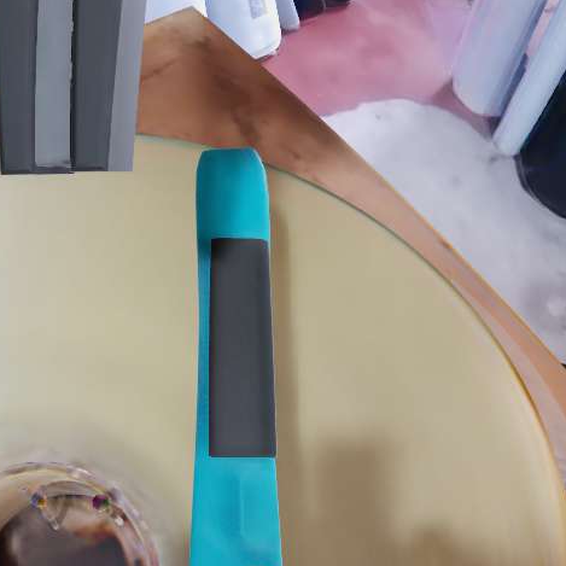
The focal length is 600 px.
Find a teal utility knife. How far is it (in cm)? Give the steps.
Pixel: (233, 496)
Endpoints: (195, 432), (276, 432)
Span in the image = 276 - 195 = 81 px
Real span ≈ 1.8 cm
Depth = focal length · real span / span in the image = 600 · 1.8 / 81 = 13.3 cm
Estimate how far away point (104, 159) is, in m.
0.071
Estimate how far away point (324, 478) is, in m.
0.199
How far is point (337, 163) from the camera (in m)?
0.343
